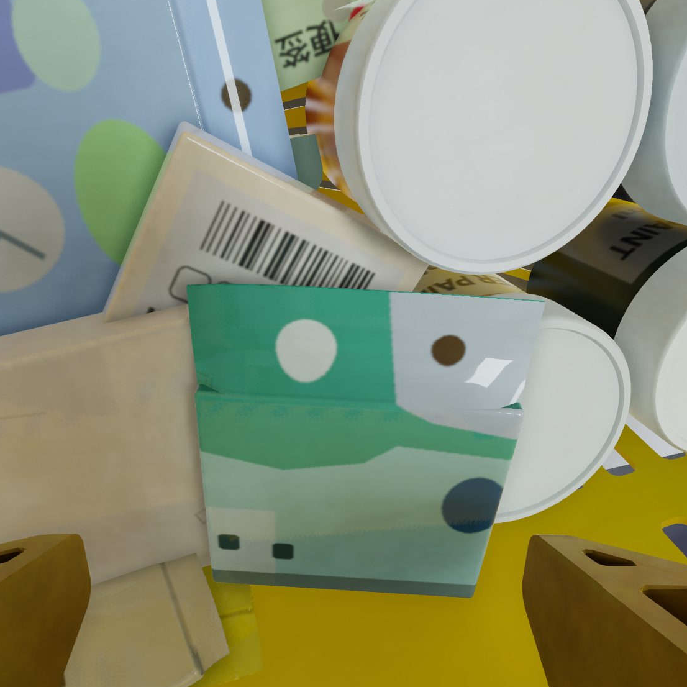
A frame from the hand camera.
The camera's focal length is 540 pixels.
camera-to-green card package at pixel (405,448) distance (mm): 106
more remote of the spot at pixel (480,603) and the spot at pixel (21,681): spot at pixel (480,603)
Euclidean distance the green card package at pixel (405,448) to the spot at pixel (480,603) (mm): 51
